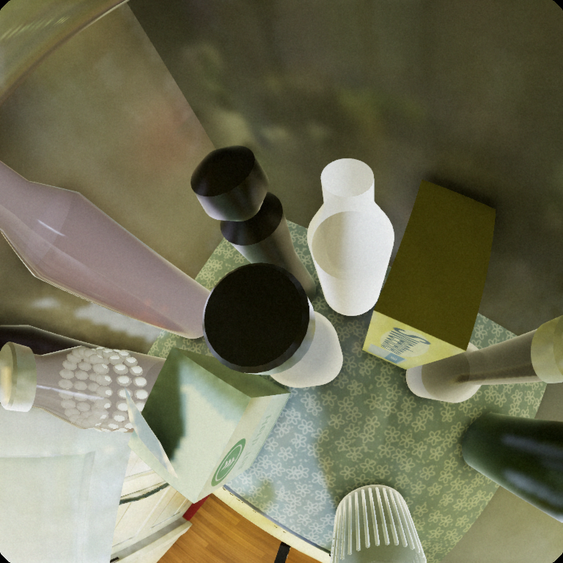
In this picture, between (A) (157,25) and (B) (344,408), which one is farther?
(B) (344,408)

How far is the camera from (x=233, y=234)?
150 millimetres

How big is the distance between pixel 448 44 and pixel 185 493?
0.28 m

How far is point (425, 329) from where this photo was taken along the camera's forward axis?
0.342 ft

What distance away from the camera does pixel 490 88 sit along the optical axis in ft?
0.22

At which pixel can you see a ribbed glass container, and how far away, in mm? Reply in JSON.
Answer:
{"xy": [359, 536], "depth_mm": 113}

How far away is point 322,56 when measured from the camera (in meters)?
0.10

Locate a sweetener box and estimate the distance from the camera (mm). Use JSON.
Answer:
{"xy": [402, 324], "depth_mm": 110}

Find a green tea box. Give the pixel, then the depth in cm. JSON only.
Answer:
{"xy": [196, 430], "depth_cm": 14.8}

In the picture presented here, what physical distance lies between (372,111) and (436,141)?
3.8 cm

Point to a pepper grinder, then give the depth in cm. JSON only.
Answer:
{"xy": [221, 181], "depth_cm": 11.1}

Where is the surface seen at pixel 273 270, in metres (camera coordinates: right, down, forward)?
(-0.003, -0.004, 0.089)

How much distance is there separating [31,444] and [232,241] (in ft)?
0.91

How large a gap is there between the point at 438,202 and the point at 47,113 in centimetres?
24.9

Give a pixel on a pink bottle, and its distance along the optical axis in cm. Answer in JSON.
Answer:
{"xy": [135, 278], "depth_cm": 17.3}

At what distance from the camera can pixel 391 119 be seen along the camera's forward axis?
0.12m

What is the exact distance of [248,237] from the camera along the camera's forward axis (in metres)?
0.15

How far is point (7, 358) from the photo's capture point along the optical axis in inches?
3.50

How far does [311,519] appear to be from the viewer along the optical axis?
192mm

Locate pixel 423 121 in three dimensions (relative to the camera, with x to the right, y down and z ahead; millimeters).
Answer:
(71, -80, 105)

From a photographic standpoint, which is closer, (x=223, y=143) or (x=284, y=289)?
(x=284, y=289)

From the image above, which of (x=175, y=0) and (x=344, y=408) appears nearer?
(x=175, y=0)
